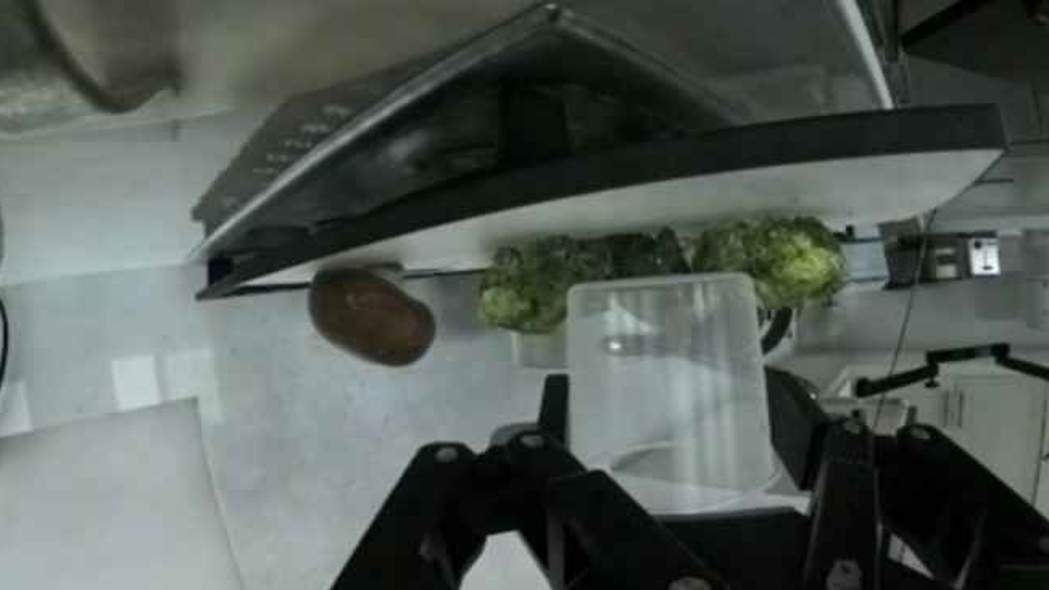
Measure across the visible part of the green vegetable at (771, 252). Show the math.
Actual size ≈ 3.6 cm
Edges: (771, 216), (771, 309)
Size in the image = 309 − 216 = 93 px
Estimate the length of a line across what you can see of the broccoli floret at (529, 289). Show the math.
Actual size ≈ 5.1 cm
Edges: (478, 300), (610, 273)
Size in the image = √((610 − 478)² + (300 − 273)²) = 135 px
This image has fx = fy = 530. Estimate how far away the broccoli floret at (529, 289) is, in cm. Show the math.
Depth = focal length × actual size ÷ size in the image = 530 × 5.1 ÷ 135 = 20.0 cm
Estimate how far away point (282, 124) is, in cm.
17.5
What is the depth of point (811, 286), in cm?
19.1
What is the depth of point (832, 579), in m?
0.068
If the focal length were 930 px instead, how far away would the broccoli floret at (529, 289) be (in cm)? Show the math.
Depth = focal length × actual size ÷ size in the image = 930 × 5.1 ÷ 135 = 35.1 cm
